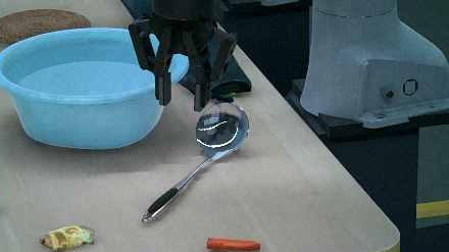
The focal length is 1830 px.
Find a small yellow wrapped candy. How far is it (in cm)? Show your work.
Location: (53, 240)
Opposite edges: (40, 242), (95, 231)
Apparent span = sqrt((95 - 40)^2 + (242 - 231)^2) = 56 px
Actual span: about 6.5 cm
Distance = focal length * actual span / apparent span = 1830 * 6.5 / 56 = 212.4 cm
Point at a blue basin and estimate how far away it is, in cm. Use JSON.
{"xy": [96, 76], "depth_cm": 245.7}
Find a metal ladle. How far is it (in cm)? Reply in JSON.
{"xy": [220, 132], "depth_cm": 235.3}
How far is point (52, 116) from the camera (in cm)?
232.6
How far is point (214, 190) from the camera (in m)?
2.242
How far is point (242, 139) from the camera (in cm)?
233.0
